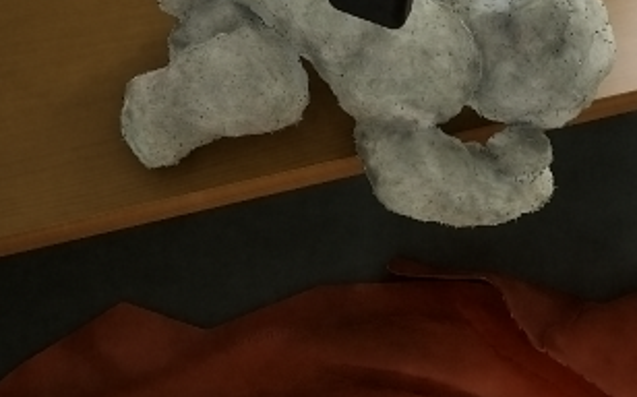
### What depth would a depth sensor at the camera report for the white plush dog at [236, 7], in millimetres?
267

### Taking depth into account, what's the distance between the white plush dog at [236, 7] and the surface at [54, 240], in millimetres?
129

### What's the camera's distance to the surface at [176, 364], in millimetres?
473

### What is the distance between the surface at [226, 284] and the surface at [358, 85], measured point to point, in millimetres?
280

